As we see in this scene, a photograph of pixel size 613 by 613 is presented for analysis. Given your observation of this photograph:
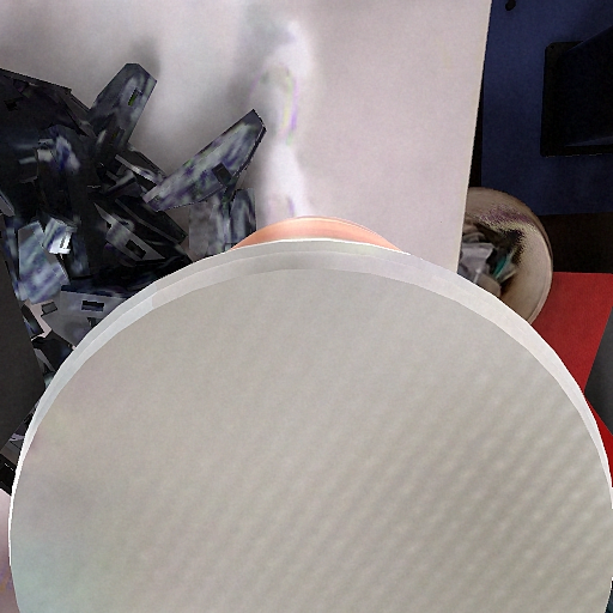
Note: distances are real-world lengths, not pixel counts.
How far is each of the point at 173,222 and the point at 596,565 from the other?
0.26m

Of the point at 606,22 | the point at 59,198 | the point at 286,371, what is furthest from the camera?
the point at 606,22

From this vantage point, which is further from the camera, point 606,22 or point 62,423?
point 606,22

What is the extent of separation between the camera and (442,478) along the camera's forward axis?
0.06 m

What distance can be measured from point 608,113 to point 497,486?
0.88 m

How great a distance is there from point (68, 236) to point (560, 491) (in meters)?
0.24

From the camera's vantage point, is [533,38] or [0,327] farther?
[533,38]

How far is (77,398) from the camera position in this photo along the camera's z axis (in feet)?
0.20

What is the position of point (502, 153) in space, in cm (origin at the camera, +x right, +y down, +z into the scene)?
(37.8, -29.4, 96.6)

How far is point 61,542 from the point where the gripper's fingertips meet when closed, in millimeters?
45

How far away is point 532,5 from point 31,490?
1112 millimetres

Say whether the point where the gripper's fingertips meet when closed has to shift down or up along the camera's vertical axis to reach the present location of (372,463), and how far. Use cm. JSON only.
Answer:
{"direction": "down", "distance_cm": 1.9}

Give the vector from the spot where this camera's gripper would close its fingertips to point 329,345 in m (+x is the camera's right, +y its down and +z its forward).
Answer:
(0.002, 0.004, -0.005)

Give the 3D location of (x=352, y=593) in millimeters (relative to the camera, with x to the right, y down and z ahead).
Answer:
(6, 39, 68)

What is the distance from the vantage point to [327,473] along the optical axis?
64 mm

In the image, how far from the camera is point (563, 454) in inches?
2.46

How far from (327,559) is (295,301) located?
0.116 ft

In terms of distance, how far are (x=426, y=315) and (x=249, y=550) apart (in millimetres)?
39

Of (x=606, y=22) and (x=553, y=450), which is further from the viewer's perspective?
(x=606, y=22)

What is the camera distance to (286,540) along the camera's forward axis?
66 mm

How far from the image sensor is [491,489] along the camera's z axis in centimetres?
6.4

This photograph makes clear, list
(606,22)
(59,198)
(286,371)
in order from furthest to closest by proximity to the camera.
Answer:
(606,22) → (59,198) → (286,371)

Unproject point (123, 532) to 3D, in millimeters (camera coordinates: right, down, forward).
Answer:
(-24, 30, 66)

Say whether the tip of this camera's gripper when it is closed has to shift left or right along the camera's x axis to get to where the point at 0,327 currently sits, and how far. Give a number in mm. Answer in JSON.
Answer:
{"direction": "left", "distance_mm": 38}

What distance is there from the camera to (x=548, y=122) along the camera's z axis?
941 millimetres

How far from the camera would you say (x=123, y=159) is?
267 millimetres

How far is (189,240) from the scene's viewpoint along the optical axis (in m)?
0.28
